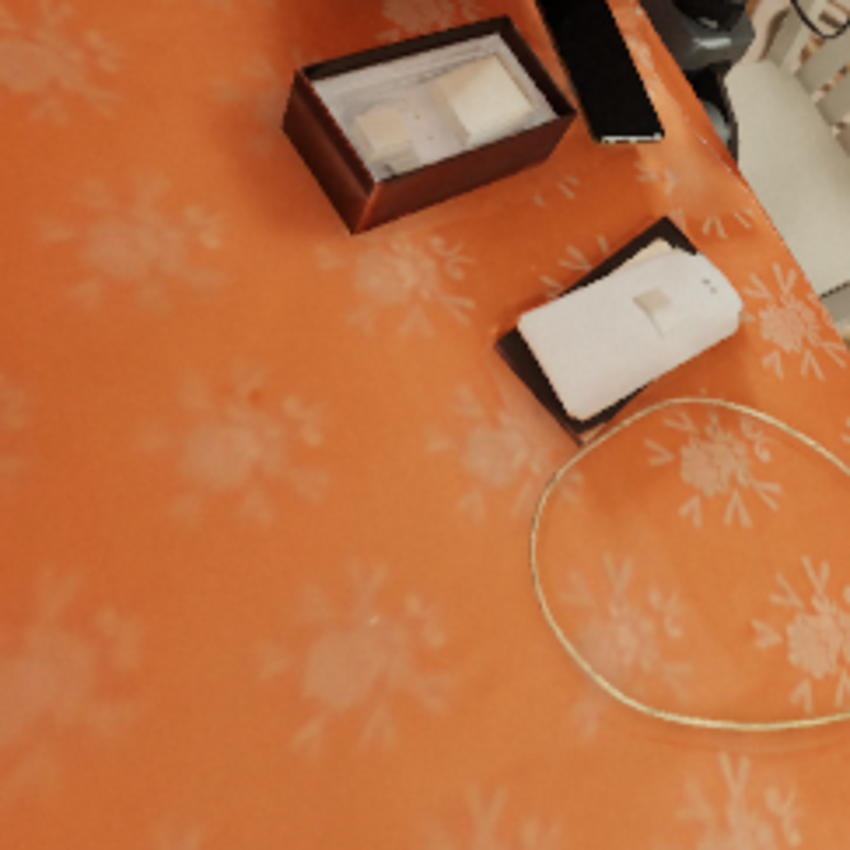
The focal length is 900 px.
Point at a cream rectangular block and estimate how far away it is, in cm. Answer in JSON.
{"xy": [491, 99], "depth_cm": 65.5}
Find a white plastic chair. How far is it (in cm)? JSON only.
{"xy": [816, 232], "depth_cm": 130.0}
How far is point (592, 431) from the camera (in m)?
0.61
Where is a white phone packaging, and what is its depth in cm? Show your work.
Position in the image: (669, 327)
Opposite edges: (608, 276), (664, 372)
Size in the image = sqrt((664 - 608)^2 + (372 - 276)^2) = 111 px
Real size ≈ 8.3 cm
Distance = focal length * real size / size in the image = 900 * 8.3 / 111 = 67.3 cm
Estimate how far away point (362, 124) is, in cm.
60.0
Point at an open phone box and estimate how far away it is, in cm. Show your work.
Position in the image: (334, 176)
Opposite edges: (399, 42), (457, 195)
Size in the image = sqrt((457 - 399)^2 + (195 - 42)^2) = 164 px
Real size ≈ 11.1 cm
Distance = focal length * real size / size in the image = 900 * 11.1 / 164 = 60.9 cm
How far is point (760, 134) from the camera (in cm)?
134.3
